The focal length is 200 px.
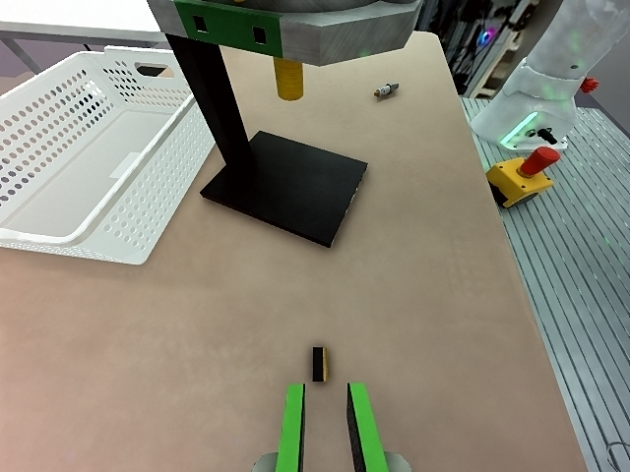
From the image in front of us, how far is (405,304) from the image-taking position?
0.633 ft

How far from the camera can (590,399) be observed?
0.256 m

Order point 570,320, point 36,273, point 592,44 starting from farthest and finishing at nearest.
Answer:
1. point 592,44
2. point 570,320
3. point 36,273

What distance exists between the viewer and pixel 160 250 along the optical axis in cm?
21.8

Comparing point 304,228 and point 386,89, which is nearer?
point 304,228

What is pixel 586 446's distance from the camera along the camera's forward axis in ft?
0.768

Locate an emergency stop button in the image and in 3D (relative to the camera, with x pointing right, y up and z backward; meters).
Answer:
(503, 181), at (0.371, 0.107, -0.390)

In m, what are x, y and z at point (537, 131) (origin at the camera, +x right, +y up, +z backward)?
(0.532, 0.250, -0.472)

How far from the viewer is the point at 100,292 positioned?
0.640 ft

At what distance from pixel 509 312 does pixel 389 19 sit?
252 millimetres

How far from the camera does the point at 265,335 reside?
0.584ft

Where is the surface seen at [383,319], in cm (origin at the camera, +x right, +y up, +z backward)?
(6.4, -7.8, -18.6)

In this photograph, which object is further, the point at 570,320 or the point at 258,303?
the point at 570,320

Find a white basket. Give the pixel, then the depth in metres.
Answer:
[142,177], 0.186 metres

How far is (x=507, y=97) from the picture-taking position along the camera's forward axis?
0.459 metres

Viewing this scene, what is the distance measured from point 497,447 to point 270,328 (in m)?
0.191

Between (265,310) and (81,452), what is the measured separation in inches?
6.01

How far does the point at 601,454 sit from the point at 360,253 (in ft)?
1.213

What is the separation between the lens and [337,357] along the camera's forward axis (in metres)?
0.171

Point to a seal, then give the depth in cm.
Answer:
[322,357], 16.5 cm
